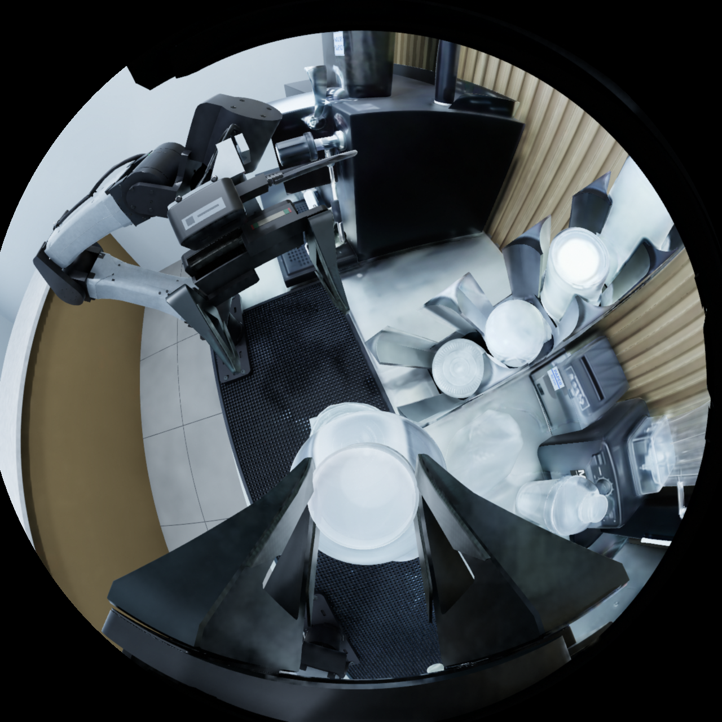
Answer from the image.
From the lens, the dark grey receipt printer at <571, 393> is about 34.8 cm away.
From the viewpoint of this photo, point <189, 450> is 125.8 cm away.
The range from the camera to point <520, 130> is 29.3 cm.
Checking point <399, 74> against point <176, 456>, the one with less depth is point <399, 74>.
